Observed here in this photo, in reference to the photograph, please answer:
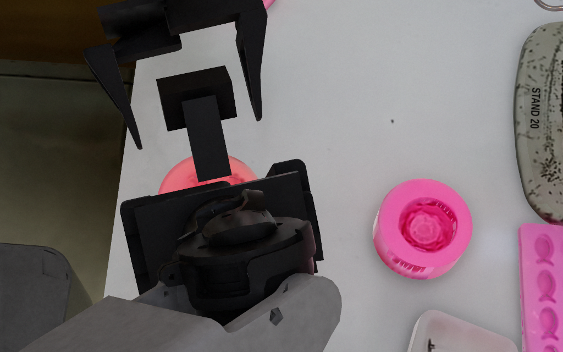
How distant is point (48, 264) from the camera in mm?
1214

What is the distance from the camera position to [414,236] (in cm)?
68.3

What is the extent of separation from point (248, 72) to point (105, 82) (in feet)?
0.34

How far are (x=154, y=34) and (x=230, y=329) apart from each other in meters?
0.36

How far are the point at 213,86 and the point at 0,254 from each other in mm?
825

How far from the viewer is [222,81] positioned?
1.626ft

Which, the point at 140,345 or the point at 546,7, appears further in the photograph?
the point at 546,7

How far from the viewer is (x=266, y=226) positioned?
0.39 m

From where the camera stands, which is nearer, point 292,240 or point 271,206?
point 292,240

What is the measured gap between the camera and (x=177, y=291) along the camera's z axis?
0.42 metres

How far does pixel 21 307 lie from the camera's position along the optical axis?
1187 mm

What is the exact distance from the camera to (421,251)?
66.7 centimetres

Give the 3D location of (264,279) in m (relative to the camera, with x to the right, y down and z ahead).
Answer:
(-0.007, 0.045, 0.370)

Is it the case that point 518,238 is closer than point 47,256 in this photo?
Yes

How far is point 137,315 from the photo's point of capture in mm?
363

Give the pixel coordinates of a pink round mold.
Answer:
(414, 213)

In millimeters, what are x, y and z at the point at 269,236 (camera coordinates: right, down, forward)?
(-5, 27, 387)

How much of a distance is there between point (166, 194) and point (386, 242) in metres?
0.21
